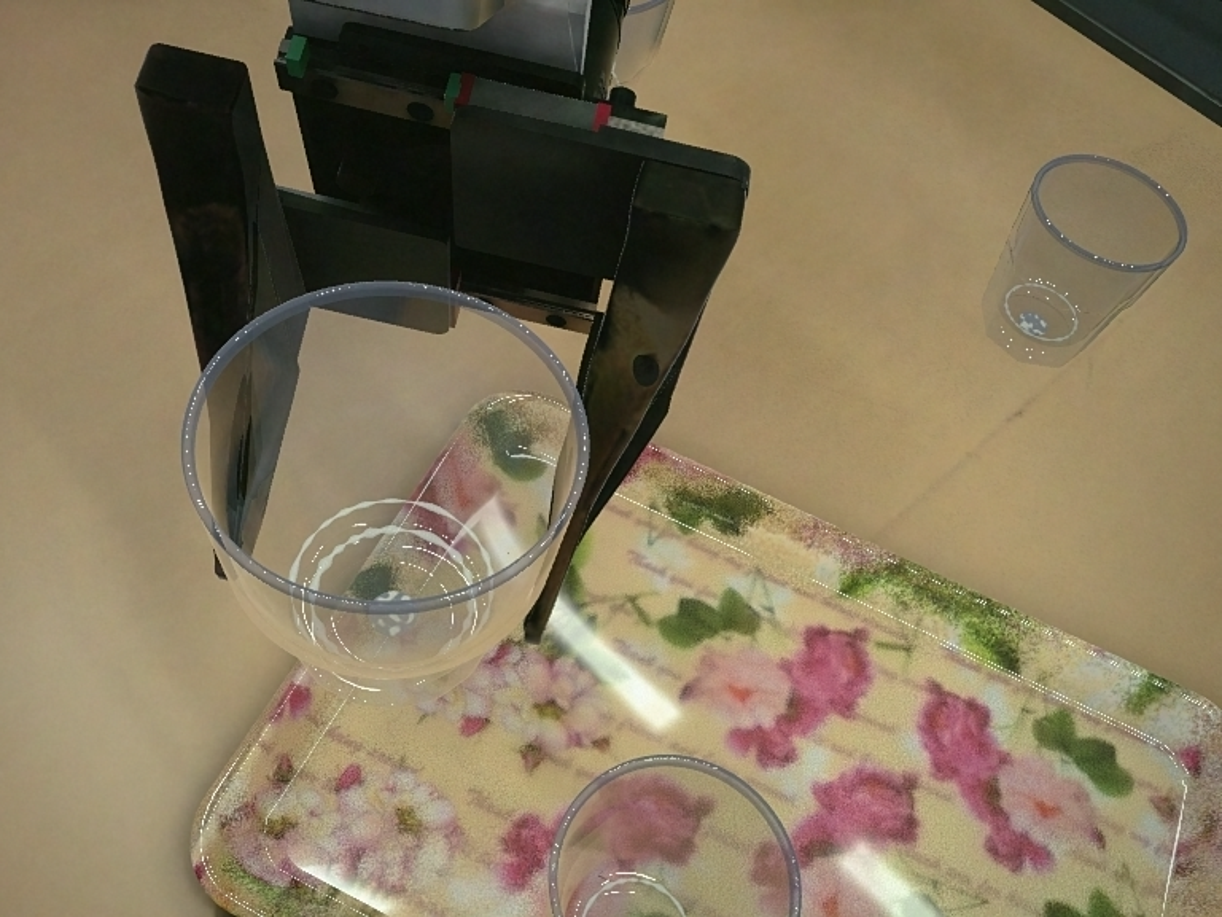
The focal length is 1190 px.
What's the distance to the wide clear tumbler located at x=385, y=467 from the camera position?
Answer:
Its depth is about 31.6 centimeters.
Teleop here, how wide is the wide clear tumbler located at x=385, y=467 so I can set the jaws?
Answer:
My estimate is 8.8 centimeters.
